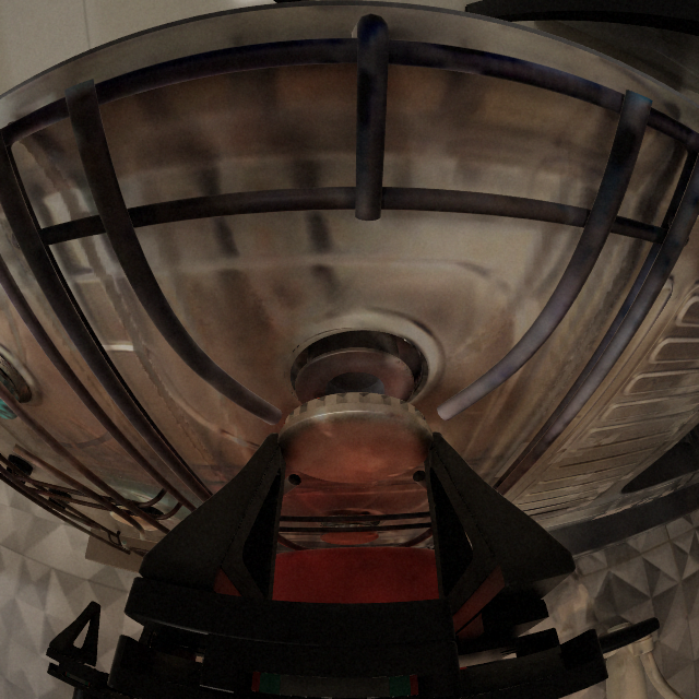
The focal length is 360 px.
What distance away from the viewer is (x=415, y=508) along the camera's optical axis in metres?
0.31

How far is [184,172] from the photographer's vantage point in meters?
0.09

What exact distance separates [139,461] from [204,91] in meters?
0.20

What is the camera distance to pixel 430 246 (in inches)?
4.38

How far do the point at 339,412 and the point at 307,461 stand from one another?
3.3 cm

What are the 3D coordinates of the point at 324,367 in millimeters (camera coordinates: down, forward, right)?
(7, 140, -10)

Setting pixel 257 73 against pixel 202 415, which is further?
pixel 202 415

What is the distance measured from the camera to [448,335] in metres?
0.14

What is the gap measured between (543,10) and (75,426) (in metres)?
0.72

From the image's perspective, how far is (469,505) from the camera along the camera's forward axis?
8.6cm

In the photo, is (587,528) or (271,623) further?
(587,528)

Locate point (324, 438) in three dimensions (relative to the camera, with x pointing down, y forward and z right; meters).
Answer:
(0.029, 0.116, -0.008)

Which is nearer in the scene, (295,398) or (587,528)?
(295,398)

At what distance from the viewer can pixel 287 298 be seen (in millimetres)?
128

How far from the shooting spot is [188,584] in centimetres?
5.9

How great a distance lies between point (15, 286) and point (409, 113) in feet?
0.47

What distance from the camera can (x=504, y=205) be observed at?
0.06 meters
